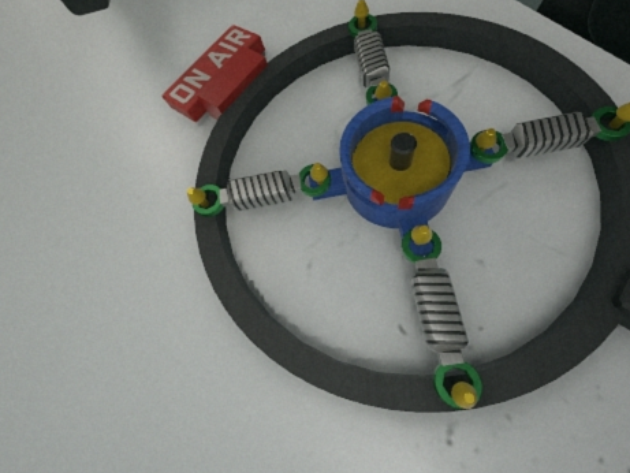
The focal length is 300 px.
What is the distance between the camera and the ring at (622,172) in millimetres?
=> 141 millimeters
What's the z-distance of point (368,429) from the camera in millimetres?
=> 137 millimeters
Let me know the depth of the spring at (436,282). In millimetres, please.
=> 130 millimeters
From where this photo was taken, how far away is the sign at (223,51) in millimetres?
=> 208 millimeters
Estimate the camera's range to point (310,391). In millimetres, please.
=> 146 millimeters
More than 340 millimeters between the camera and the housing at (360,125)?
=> no
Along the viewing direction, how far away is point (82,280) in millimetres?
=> 185 millimeters
